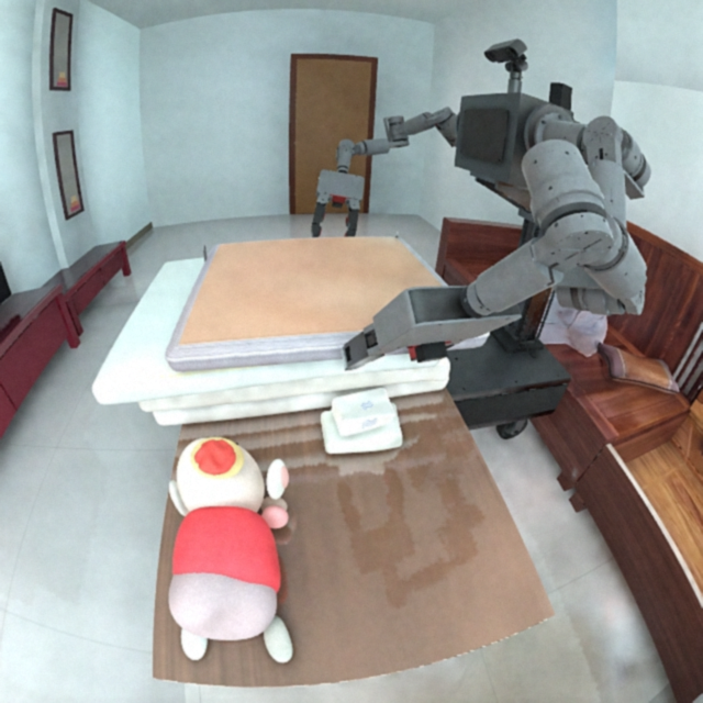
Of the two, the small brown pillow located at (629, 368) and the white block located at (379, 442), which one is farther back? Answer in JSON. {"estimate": "small brown pillow"}
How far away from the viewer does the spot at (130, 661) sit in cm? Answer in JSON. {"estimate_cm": 54.7}
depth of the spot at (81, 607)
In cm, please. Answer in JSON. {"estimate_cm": 63.2}
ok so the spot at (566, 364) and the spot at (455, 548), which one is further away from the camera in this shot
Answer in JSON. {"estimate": "spot at (566, 364)"}
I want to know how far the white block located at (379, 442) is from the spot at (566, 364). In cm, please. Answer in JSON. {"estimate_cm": 98.6}
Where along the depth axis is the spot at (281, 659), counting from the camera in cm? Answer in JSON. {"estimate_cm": 35.6}
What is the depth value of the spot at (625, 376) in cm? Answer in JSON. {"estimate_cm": 111.3}
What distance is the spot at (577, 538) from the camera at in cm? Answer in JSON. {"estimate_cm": 94.1}
